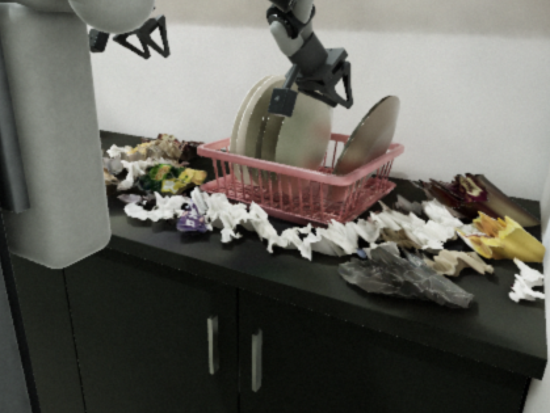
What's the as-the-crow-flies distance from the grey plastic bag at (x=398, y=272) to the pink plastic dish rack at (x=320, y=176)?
Around 0.215 m
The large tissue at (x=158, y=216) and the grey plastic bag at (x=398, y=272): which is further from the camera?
The large tissue
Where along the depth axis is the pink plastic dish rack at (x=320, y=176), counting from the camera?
Around 0.827 m
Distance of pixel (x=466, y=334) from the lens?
Around 0.600 m
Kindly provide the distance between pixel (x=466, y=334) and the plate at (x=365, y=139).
Around 0.384 m
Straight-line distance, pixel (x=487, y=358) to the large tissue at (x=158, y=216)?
Around 0.591 m
